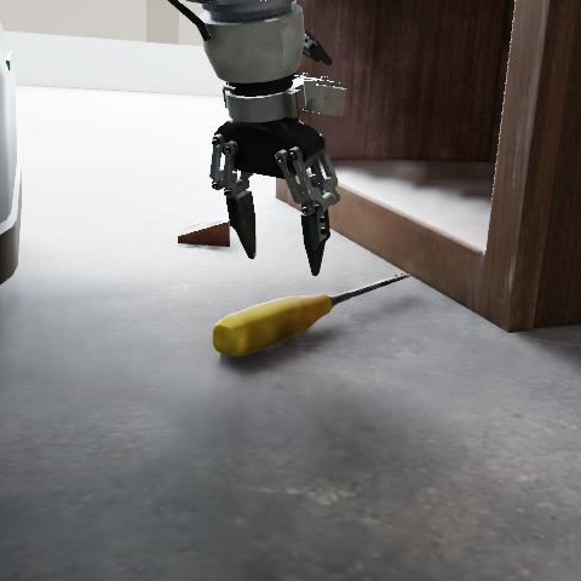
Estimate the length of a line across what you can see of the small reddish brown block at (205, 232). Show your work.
Physical size ≈ 6.0 cm
Endpoints: (180, 232), (229, 232)
Apparent size = 229 - 180 = 49 px
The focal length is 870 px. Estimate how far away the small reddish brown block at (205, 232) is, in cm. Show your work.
Depth = focal length · physical size / apparent size = 870 · 6.0 / 49 = 106.5 cm
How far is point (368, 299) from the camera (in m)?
0.897
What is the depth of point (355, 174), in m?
1.246
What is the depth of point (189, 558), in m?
0.435
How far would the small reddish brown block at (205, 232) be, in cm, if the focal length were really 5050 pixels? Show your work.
Depth = focal length · physical size / apparent size = 5050 · 6.0 / 49 = 618.4 cm
